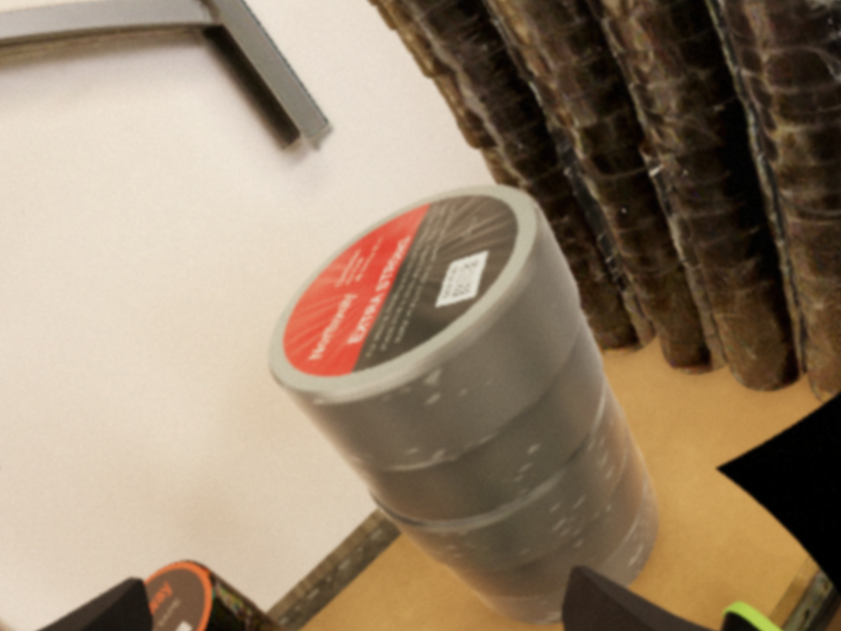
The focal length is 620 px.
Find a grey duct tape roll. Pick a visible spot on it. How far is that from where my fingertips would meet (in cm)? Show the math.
Where the fingertips would meet: pixel (356, 603), depth ≈ 12.0 cm
Grey duct tape roll: pixel (413, 283), depth ≈ 27.8 cm
Ahead = object depth − fingertip depth = 27.8 − 12.0 = 15.8 cm
Right of the fingertips ≈ 2.6 cm
Down from the fingertips ≈ -7.7 cm
Distance = √(ahead² + right² + down²) = √(15.8² + 2.6² + (-7.7)²) = 17.8 cm
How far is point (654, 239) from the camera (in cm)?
37.2
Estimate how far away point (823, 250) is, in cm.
27.0
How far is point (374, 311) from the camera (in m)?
0.279
